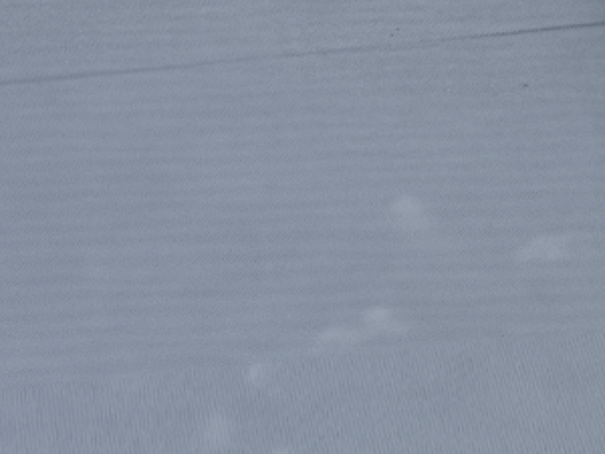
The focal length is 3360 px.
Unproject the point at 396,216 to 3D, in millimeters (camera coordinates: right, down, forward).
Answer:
(36, -4, 1292)

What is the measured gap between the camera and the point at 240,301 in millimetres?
1250

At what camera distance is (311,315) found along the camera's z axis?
123.9 centimetres

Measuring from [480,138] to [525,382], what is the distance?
170 mm

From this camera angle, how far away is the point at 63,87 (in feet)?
4.575

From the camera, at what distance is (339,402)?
46.90 inches

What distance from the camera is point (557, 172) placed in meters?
1.311

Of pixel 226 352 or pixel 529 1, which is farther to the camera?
pixel 529 1

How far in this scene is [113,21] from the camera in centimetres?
144.0

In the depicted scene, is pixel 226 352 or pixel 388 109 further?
pixel 388 109

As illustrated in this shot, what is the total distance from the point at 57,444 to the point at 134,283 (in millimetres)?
103

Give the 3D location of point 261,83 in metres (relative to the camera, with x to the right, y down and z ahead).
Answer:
(-0.017, -0.059, 1.386)

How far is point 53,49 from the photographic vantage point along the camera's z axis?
1.422 m

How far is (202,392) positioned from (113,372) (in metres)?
0.036

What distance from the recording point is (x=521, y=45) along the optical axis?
1398mm

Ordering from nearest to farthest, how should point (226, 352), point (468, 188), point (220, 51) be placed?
1. point (226, 352)
2. point (468, 188)
3. point (220, 51)

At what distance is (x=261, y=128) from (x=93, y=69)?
0.295 ft

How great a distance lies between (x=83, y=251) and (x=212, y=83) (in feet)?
0.430

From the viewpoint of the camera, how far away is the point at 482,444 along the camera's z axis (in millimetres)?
1164

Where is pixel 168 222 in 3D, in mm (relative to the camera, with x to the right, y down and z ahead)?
(-52, -2, 1300)

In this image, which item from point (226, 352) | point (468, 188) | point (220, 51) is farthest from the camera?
point (220, 51)

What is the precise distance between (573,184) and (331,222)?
9.6 cm
